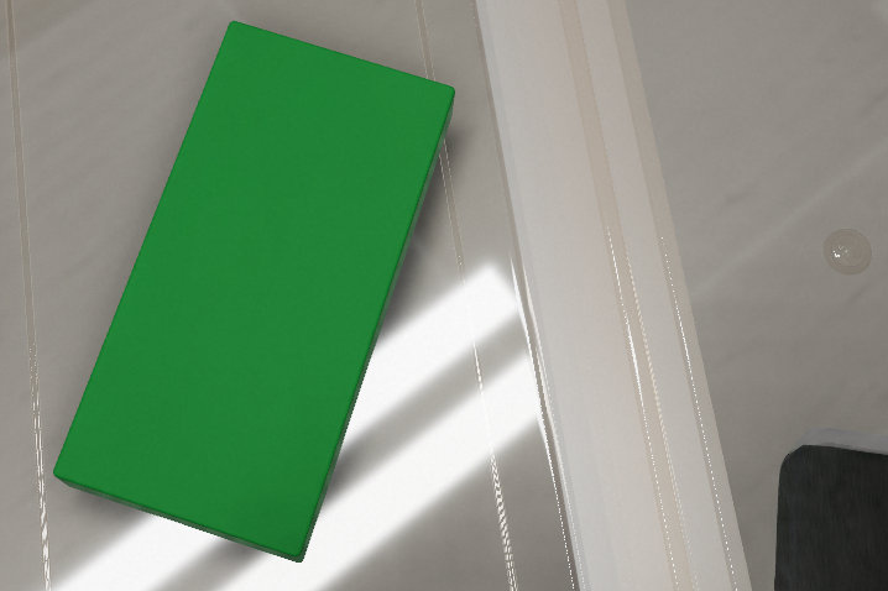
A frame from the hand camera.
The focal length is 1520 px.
**which way to nudge the arm for the green toy brick seen at (261, 327), left or right**
left

**which way to nudge the arm for the point at (66, 448), left or right**
left

**which way to nudge the arm for the point at (165, 330), left or right**
left

